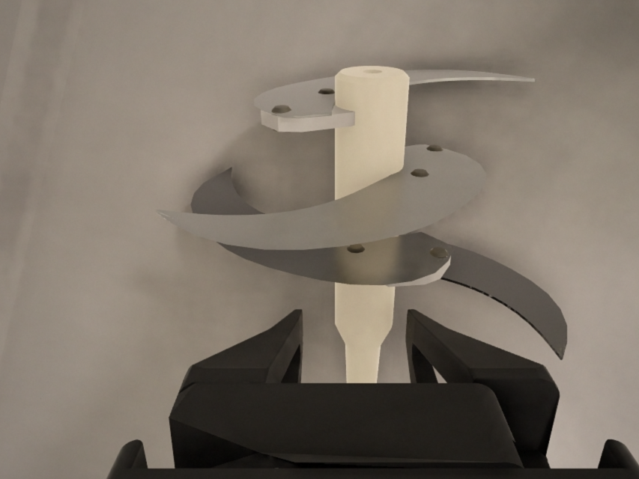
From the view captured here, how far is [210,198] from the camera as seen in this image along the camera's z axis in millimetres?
186

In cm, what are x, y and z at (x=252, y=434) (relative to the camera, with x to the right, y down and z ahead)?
(-1.4, 4.0, 10.3)

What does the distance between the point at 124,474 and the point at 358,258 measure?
8.5 centimetres

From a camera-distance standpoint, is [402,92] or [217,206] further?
[217,206]

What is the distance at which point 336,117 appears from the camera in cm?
14.2

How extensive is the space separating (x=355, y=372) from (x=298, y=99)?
106 mm

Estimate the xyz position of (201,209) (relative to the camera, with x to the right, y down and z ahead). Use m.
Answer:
(-0.042, -0.010, 0.179)

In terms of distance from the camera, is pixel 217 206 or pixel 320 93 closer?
pixel 320 93

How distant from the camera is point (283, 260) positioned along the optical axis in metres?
0.152

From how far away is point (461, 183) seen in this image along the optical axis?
0.481 ft

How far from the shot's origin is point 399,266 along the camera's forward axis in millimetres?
148

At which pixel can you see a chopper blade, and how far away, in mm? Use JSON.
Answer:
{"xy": [389, 191], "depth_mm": 141}

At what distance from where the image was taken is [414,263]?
0.490 feet

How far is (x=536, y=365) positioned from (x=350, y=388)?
0.044 meters

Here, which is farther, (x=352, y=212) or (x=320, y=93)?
(x=320, y=93)

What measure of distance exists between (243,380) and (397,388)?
0.034 metres

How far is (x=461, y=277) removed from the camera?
0.181 m

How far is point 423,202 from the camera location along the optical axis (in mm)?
135
